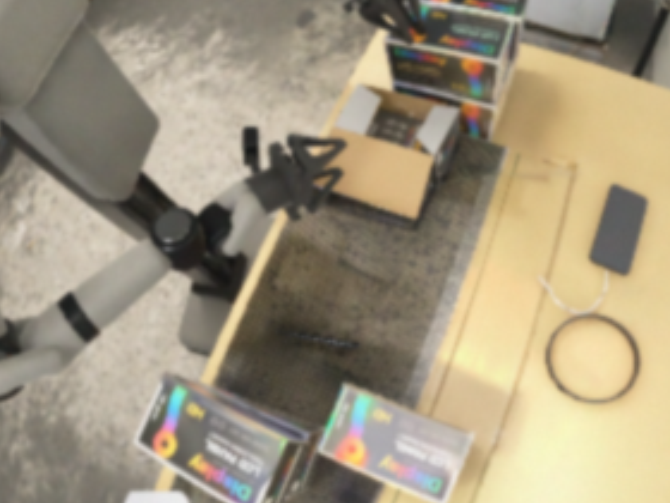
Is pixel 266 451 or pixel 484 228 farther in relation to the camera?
pixel 484 228

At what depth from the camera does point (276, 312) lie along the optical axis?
2.515 feet

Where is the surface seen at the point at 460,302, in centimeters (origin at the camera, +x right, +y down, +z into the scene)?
(19.3, 8.1, 71.3)

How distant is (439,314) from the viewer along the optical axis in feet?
2.333

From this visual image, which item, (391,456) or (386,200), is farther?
(386,200)

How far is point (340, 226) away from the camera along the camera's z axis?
798 mm

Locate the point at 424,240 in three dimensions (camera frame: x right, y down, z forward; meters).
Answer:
(0.145, -0.017, 0.759)

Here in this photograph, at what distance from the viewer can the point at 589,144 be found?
761 mm

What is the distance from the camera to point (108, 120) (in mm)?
652

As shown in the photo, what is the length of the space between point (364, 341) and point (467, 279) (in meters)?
0.188

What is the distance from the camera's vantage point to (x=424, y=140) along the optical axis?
27.94 inches

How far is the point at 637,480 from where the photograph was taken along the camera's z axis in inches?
21.75

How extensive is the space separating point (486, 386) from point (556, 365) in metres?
0.111

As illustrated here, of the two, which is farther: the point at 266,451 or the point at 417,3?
the point at 417,3

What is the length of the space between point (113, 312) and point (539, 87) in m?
0.824

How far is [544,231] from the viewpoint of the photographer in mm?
733

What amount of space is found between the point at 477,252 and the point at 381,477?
0.380 meters
